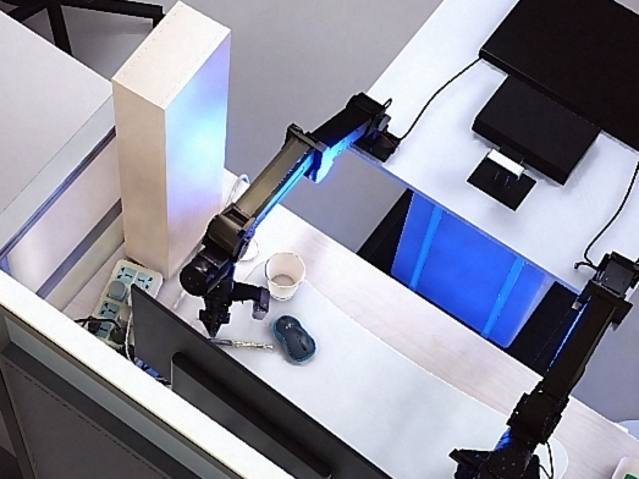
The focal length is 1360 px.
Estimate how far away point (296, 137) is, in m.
2.489
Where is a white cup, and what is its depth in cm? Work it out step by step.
Position in the image: (277, 270)
Edge pixels: (285, 251), (285, 300)
Apparent span = 300 - 251 = 49 px
Actual span ~ 9.8 cm
Distance = focal length * actual span / apparent span = 1360 * 9.8 / 49 = 272.0 cm
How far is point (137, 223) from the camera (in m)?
2.587
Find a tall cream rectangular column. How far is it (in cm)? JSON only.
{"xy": [174, 117], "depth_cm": 222.6}
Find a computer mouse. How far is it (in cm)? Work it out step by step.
Position in the image: (301, 345)
Edge pixels: (279, 317), (309, 357)
Apparent span = sqrt((309 - 279)**2 + (357 - 317)**2) = 50 px
Actual span ~ 9.6 cm
Distance = focal length * actual span / apparent span = 1360 * 9.6 / 50 = 261.1 cm
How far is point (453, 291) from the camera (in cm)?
329.3
